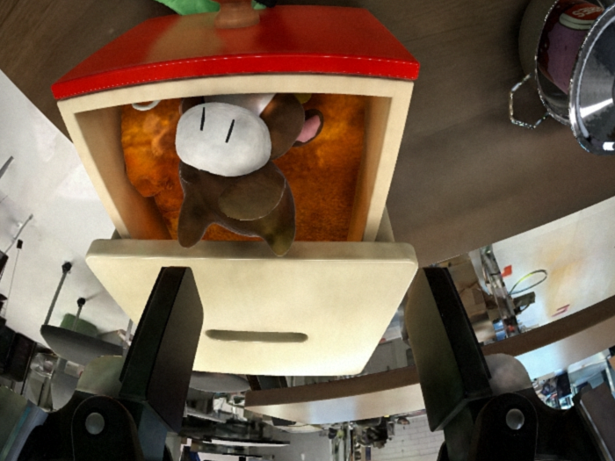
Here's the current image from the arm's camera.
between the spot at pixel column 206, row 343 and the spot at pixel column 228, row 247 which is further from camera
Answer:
spot at pixel column 206, row 343
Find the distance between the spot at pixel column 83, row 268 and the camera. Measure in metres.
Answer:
1.584
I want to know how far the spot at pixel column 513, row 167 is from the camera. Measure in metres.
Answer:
0.222
